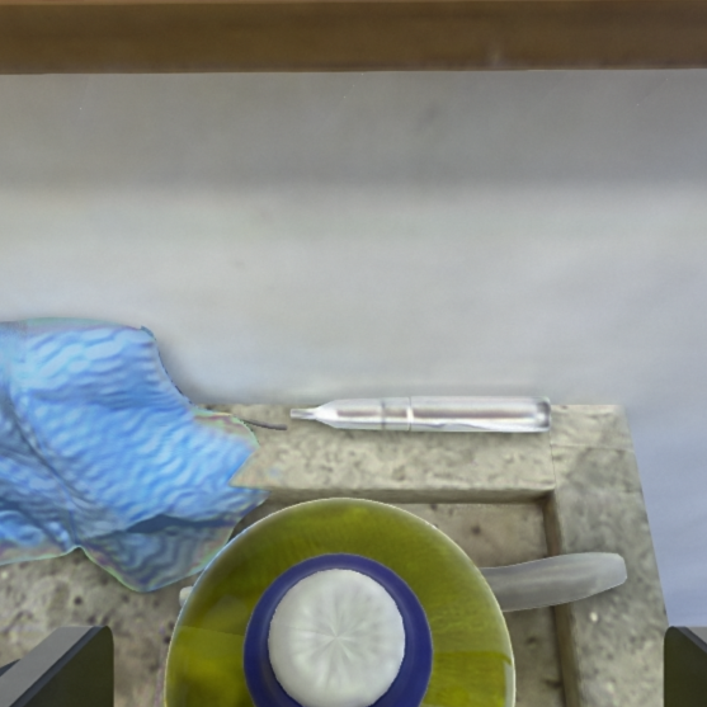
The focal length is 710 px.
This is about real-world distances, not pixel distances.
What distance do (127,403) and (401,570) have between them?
0.188m

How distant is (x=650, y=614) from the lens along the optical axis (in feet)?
0.898

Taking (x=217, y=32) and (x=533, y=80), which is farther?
(x=533, y=80)

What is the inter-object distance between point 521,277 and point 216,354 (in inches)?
4.74

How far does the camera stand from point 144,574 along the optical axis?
0.300 m

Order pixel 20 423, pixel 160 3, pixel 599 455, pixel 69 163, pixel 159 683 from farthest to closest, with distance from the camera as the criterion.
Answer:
pixel 599 455, pixel 159 683, pixel 20 423, pixel 69 163, pixel 160 3

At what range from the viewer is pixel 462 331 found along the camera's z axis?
0.262 metres

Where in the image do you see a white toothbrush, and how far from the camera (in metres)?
(552, 575), 0.274 metres

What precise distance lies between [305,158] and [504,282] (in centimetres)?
8.4

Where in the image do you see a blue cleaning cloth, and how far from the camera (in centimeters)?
(10, 446), 27.5 centimeters

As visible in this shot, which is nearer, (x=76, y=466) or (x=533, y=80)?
(x=533, y=80)

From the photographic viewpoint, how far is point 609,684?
26.2 cm

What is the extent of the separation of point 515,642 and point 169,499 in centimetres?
15.5

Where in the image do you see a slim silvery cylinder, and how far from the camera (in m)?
(515, 408), 0.302 m

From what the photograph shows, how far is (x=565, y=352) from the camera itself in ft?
0.903

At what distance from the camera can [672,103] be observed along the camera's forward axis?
16.9 centimetres

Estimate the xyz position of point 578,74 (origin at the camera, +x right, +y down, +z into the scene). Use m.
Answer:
(0.051, -0.063, 0.162)

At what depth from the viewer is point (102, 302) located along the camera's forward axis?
0.246 meters

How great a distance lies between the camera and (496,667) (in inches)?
4.61

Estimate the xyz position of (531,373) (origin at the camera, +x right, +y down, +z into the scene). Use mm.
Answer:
(73, 9, 291)
